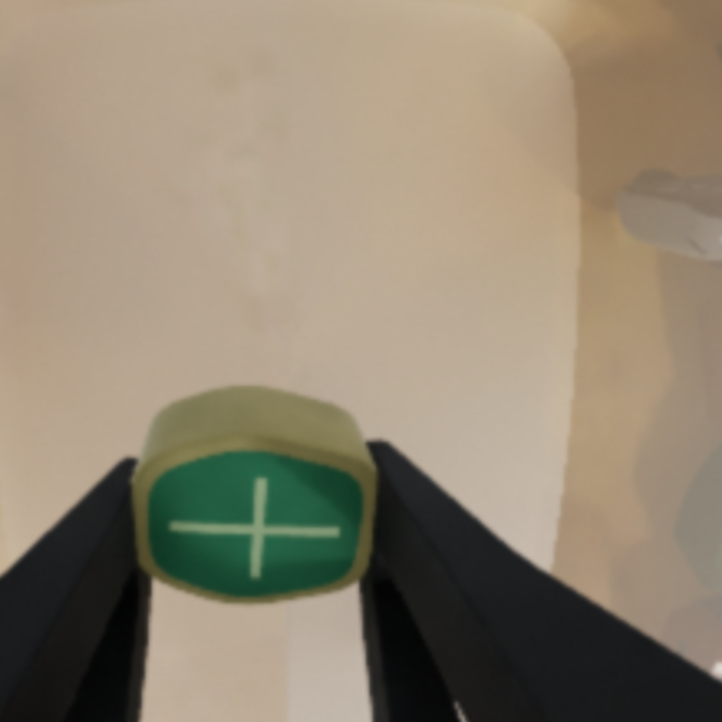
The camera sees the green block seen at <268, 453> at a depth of 70 mm.
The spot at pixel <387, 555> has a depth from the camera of 67 mm.
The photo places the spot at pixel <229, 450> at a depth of 69 mm.
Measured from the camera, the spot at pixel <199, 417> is 75 mm away.
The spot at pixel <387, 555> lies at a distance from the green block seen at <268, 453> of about 17 mm.
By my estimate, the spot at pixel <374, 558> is 75 mm from the camera.
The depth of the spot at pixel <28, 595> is 44 mm.
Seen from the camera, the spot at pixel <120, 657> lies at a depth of 66 mm.
